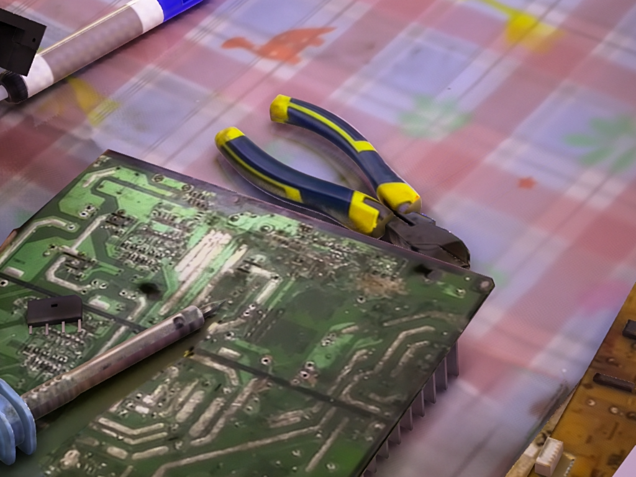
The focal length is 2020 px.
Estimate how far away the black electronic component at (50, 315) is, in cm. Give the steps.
Physical size: about 2.5 cm
Opposite edges: (27, 318), (82, 313)
Apparent size = sqrt((82 - 27)^2 + (318 - 313)^2) = 55 px
Depth = focal length * physical size / apparent size = 2020 * 2.5 / 55 = 91.8 cm
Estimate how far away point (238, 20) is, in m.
1.159
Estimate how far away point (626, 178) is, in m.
1.039
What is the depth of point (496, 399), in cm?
93.2
